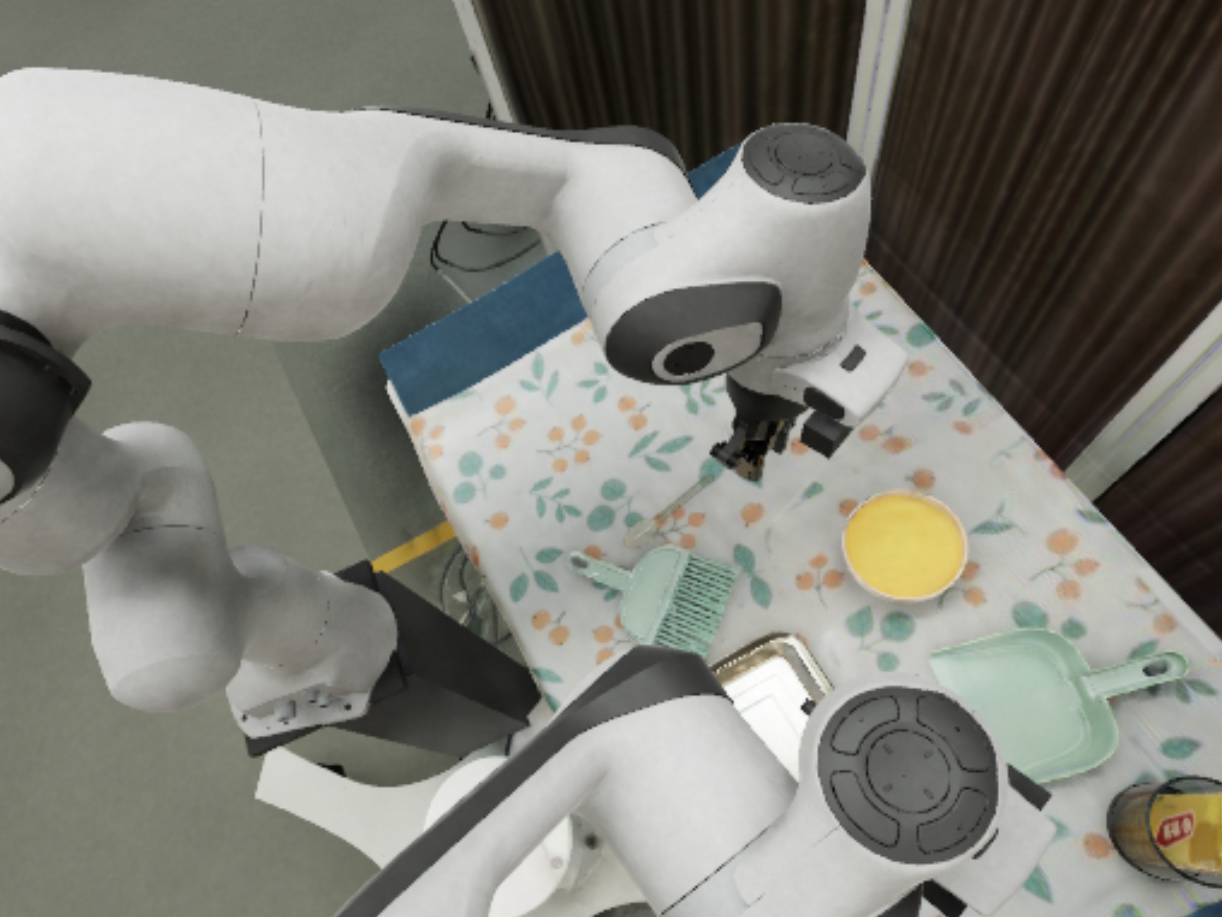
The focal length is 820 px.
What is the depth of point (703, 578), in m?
0.910
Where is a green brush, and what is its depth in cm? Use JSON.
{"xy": [641, 586], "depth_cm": 92.5}
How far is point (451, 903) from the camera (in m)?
0.299
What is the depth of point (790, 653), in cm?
85.7
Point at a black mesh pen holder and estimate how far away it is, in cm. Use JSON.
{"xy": [1136, 805], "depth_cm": 69.5}
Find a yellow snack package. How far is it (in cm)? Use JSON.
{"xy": [1208, 819], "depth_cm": 61.2}
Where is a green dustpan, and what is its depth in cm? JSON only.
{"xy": [1037, 718], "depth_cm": 78.7}
